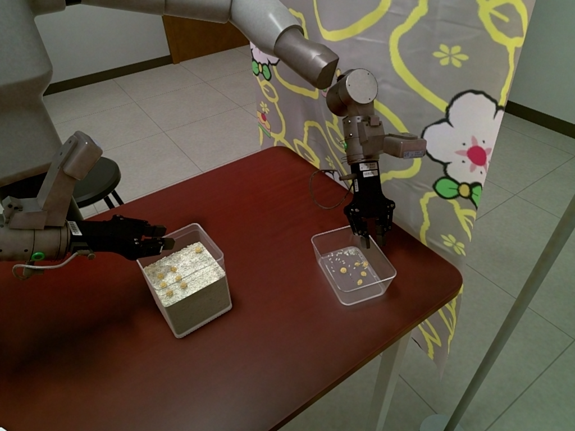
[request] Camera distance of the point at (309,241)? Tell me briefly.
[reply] About 31.1 inches.
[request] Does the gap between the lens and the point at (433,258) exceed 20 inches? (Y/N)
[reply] Y.
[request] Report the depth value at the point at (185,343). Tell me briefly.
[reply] Roughly 24.7 inches from the viewpoint.
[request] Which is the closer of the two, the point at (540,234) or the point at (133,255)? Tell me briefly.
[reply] The closer one is the point at (133,255).
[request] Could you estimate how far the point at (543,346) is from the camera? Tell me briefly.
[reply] 55.1 inches from the camera.
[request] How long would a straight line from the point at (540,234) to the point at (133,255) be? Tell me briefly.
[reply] Looks like 73.6 inches.
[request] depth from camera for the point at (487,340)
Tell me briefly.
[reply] Looks like 56.0 inches.
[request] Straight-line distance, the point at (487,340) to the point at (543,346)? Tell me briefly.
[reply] Roughly 7.3 inches.
